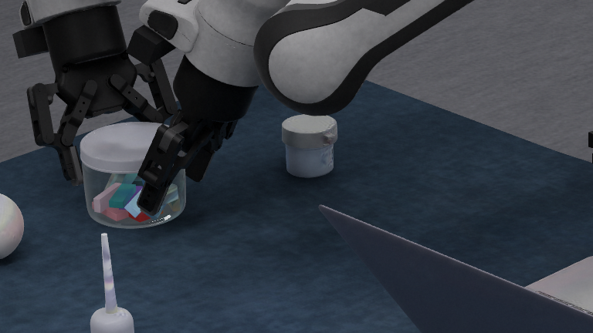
Need depth of the surface at (76, 30) from the camera. Approx. 2.30 m
Quick one: the small white jar at (319, 166) or the surface at (436, 262), which is farther out from the camera? The small white jar at (319, 166)
The surface at (73, 123) or the surface at (418, 31): which one is nearer the camera? The surface at (418, 31)
Tell me if the surface at (506, 166) is nearer to the camera than 5.8 m. Yes
What's the depth to the small white squeeze bottle at (122, 317)? Approx. 1.90 m
Estimate the camera's range to the surface at (160, 137). Approx. 2.18 m
What's the camera's distance to the surface at (496, 316)? Approx. 1.83 m
How far is it from the small white jar at (319, 166) over to the small white squeeze bottle at (122, 317)? Approx. 0.51 m
